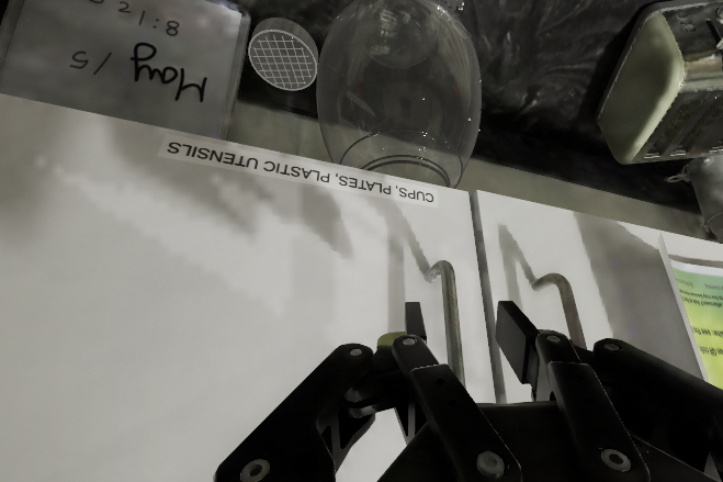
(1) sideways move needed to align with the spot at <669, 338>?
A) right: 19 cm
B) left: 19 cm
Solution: A)
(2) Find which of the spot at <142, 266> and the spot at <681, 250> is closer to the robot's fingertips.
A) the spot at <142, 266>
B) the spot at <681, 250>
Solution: A)
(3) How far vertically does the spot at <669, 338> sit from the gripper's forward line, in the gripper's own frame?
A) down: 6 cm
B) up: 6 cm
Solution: A)
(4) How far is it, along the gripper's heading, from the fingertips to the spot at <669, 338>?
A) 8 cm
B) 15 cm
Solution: A)
